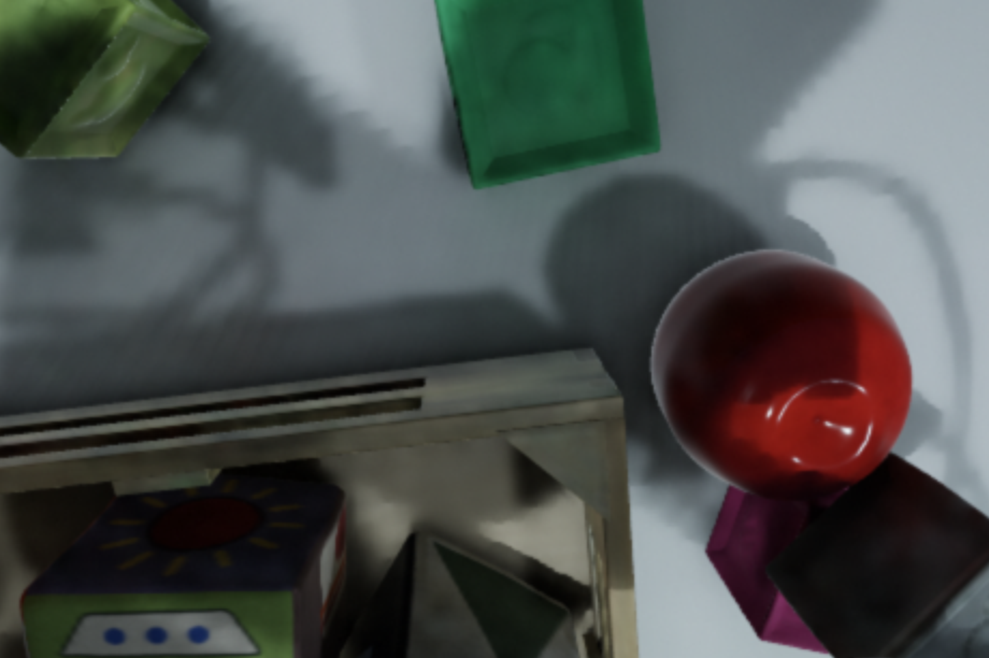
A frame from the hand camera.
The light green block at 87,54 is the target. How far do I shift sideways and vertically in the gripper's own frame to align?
Move 117 mm left and 105 mm up.
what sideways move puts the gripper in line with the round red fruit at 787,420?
From here, 74 mm right.
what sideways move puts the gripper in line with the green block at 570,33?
From here, 12 mm right.
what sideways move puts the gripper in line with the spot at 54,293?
From here, 172 mm left.
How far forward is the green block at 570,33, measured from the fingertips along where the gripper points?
102 mm ahead.
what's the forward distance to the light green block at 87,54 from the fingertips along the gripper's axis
Roughly 97 mm ahead of the tips.
